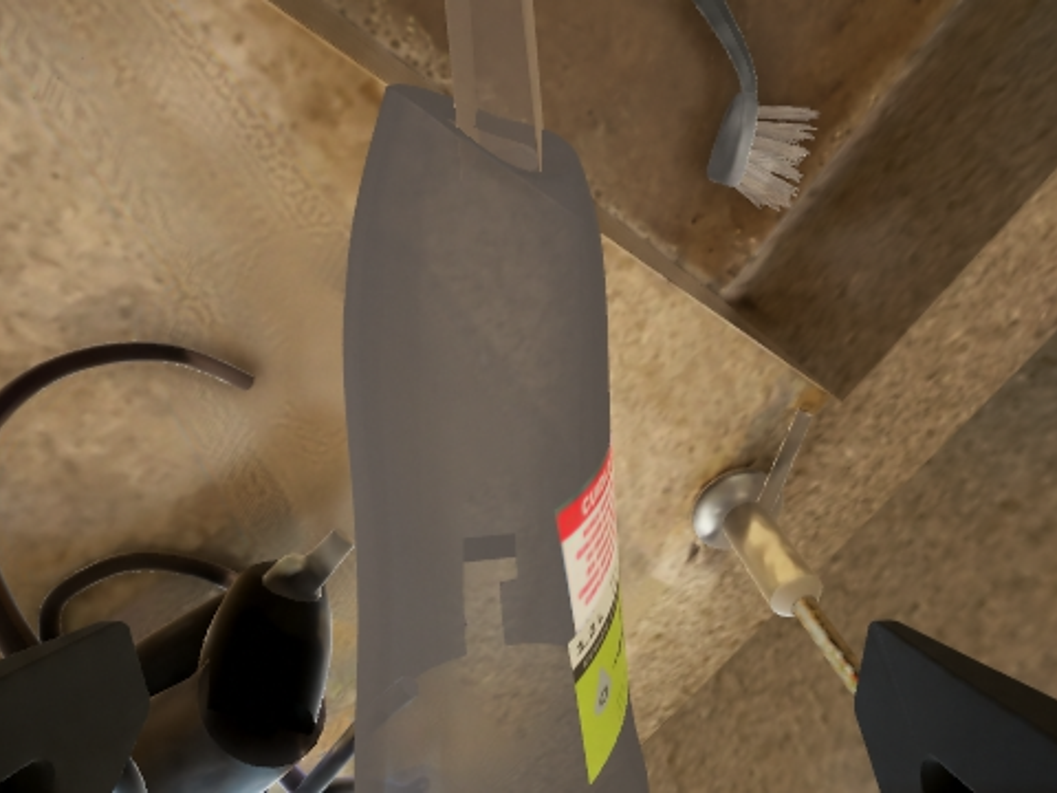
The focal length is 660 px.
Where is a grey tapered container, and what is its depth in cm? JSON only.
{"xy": [472, 450], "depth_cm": 17.7}
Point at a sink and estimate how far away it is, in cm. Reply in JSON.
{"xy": [965, 183], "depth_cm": 31.3}
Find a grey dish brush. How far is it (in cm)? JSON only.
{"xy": [765, 144], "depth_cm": 35.2}
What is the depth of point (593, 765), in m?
0.226
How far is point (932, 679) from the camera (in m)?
0.065
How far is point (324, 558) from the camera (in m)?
0.235
